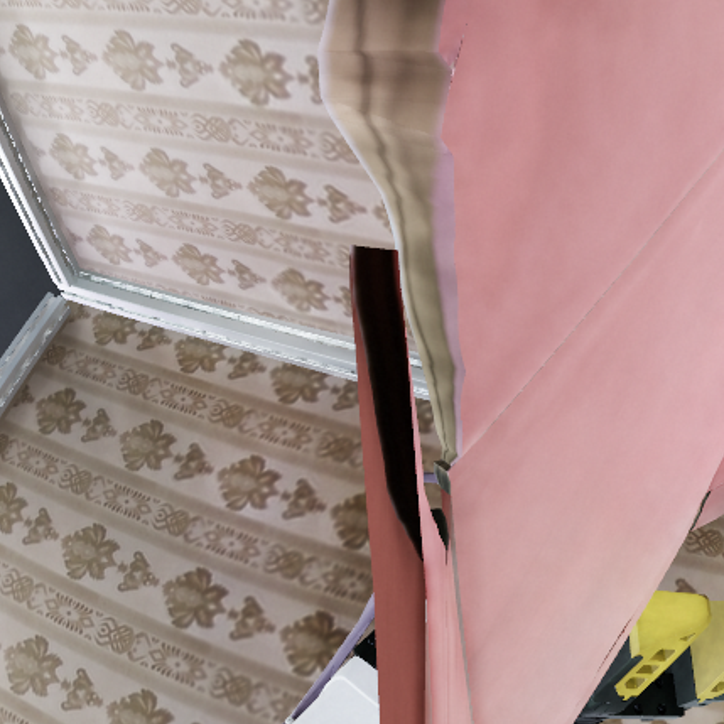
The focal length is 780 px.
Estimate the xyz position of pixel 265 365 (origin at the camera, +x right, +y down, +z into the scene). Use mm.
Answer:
(-114, 4, 925)

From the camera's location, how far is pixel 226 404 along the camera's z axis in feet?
2.951

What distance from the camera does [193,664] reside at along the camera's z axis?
2.383 feet

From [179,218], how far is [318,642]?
46.6 centimetres

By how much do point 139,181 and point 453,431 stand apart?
844 millimetres

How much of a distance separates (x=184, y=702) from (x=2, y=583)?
0.838ft

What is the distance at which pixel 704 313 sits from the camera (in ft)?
0.202

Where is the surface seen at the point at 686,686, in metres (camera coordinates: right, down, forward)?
(0.165, 0.175, 0.365)

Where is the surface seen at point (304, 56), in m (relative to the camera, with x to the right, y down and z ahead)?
(-0.052, -0.247, 0.604)

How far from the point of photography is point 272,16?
581mm

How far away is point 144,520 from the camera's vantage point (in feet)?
2.699

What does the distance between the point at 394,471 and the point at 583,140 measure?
0.014 metres

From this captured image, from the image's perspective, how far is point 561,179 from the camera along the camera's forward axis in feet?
0.090

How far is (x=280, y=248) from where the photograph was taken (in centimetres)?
81.5

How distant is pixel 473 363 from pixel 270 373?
2.940 ft

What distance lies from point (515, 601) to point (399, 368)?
3.8 centimetres

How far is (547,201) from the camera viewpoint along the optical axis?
27 mm

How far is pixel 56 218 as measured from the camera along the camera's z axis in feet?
3.077
